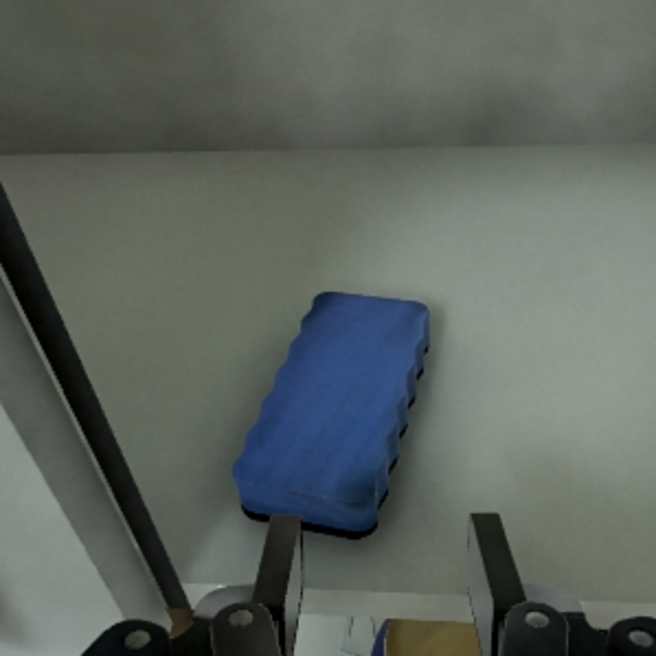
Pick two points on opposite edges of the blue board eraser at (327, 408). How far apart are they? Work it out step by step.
True size ≈ 5.4 cm
Opposite edges: (272, 392), (405, 431)
Apparent size = √((405 − 272)² + (431 − 392)²) = 139 px
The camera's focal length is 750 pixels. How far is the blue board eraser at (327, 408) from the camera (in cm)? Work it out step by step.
Distance = focal length × true size / apparent size = 750 × 5.4 / 139 = 29.1 cm
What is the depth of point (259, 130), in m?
0.470
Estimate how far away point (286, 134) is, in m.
0.470
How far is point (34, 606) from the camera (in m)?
0.232
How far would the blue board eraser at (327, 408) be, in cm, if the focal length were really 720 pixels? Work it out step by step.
Distance = focal length × true size / apparent size = 720 × 5.4 / 139 = 28.0 cm
